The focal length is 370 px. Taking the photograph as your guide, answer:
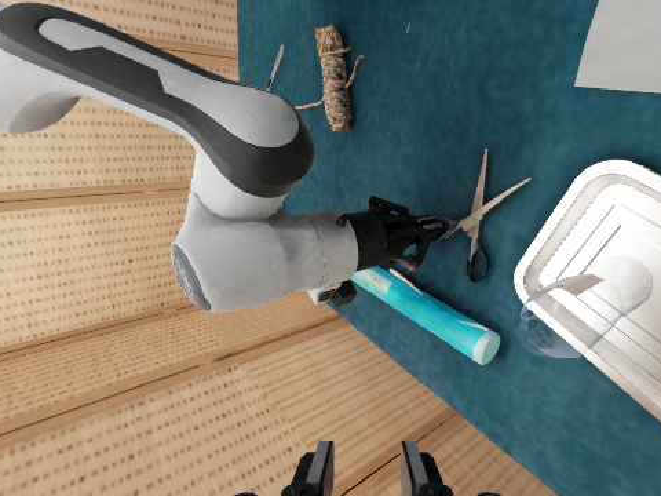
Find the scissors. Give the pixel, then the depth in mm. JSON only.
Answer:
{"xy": [470, 226], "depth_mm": 481}

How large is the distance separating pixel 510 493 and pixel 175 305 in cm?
140.3

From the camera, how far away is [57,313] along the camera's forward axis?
1.415 metres

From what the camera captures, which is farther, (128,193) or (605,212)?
(128,193)

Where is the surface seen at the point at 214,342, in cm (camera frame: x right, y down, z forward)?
(-39.6, 32.8, 132.9)

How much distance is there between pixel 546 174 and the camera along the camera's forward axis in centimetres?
39.4

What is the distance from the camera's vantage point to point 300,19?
745mm

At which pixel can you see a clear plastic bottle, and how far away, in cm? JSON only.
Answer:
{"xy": [609, 295], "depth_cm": 26.9}

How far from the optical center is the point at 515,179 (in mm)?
425

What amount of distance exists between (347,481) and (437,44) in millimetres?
1067

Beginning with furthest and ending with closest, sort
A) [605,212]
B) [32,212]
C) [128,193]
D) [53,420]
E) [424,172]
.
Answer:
[128,193], [32,212], [53,420], [424,172], [605,212]

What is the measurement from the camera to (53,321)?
1415 mm

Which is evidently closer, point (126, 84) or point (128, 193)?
point (126, 84)

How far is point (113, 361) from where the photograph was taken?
1.254 metres

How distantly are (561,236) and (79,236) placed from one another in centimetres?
150.4

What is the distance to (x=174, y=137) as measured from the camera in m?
1.432

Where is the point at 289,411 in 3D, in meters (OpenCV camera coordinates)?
(-0.119, 0.502, 1.151)

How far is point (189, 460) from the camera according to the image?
3.274 feet

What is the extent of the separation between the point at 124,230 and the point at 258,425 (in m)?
0.874
